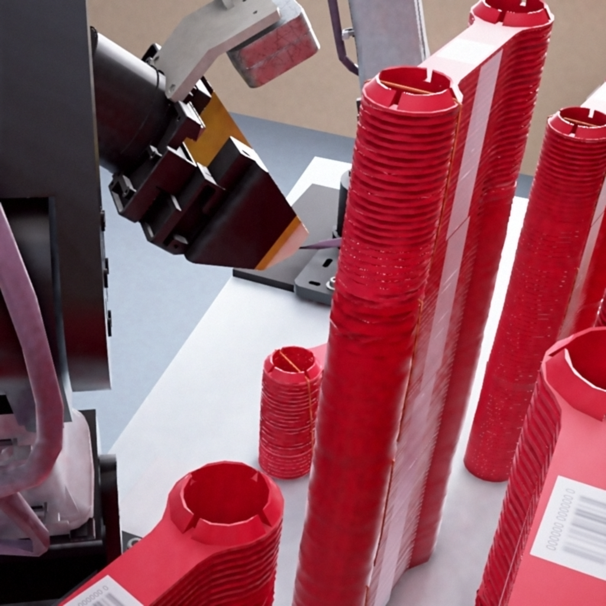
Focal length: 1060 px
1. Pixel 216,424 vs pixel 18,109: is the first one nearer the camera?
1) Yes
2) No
2
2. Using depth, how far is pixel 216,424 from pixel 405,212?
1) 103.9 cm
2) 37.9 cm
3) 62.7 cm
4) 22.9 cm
2
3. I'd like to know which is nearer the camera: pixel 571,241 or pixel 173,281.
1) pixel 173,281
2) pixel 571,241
2
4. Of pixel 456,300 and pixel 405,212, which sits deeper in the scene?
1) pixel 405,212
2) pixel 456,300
2
